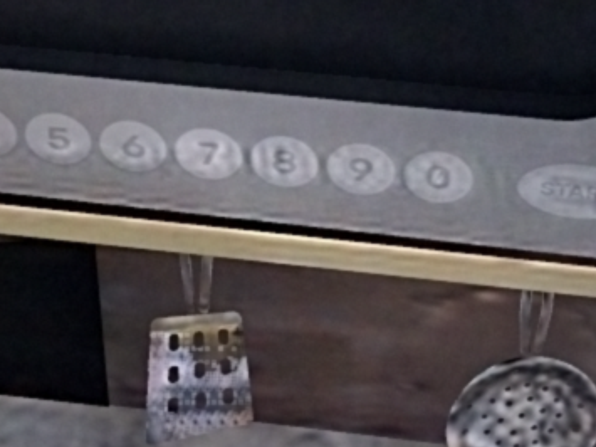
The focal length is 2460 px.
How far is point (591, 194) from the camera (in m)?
0.507
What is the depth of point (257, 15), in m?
0.497
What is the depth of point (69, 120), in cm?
51.7
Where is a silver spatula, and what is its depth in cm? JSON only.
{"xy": [240, 409], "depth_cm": 73.6}
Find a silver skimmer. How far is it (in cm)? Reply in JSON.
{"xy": [571, 415], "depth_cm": 71.7}
